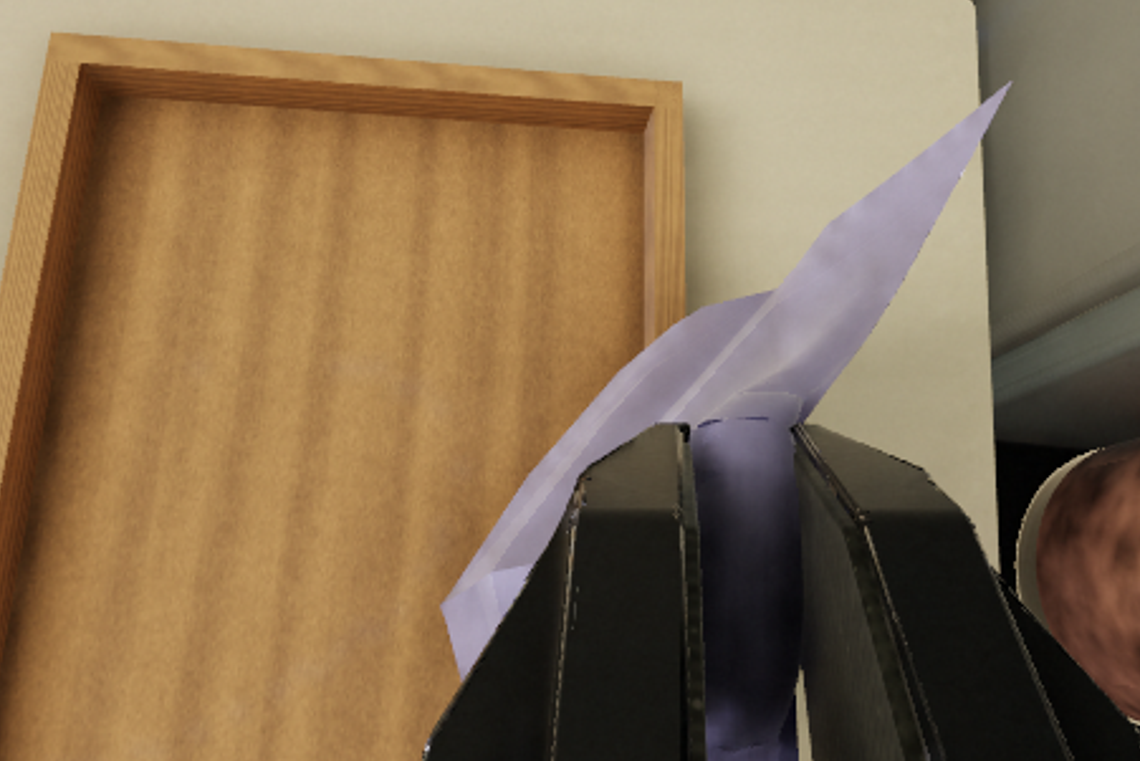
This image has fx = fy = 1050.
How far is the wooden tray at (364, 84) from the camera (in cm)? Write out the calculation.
Real span ≈ 14.7 cm
Edges: (68, 62), (654, 107)
Apparent span = √((654 − 68)² + (107 − 62)²) = 588 px
Depth = focal length × real span / apparent span = 1050 × 14.7 / 588 = 26.2 cm
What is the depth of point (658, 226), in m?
0.271
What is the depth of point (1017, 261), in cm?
31.1
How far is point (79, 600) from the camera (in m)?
0.238
